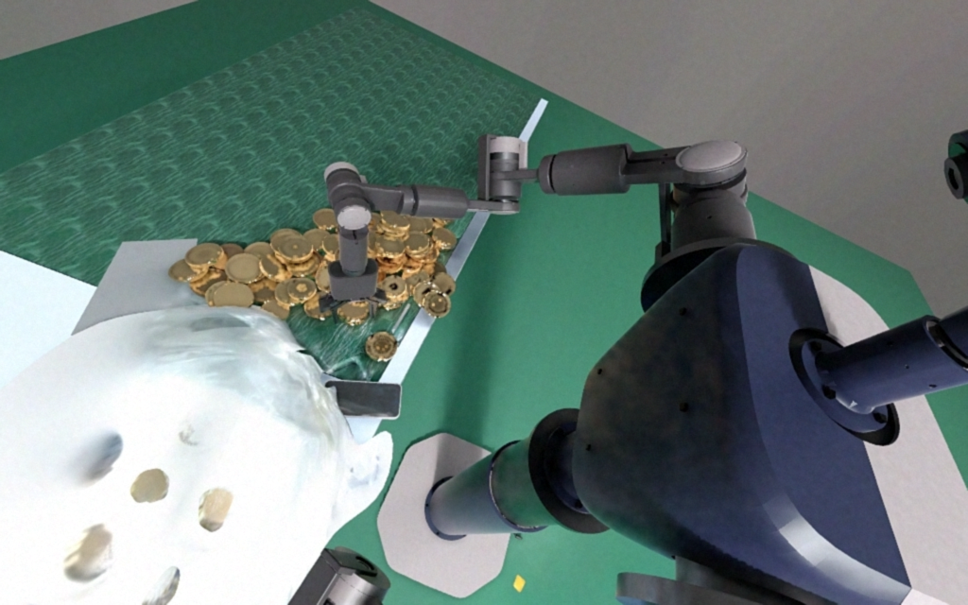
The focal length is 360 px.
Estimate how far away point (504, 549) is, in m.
1.351
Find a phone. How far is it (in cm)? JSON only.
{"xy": [359, 393], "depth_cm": 77.2}
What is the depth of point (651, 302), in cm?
48.6
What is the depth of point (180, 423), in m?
0.595
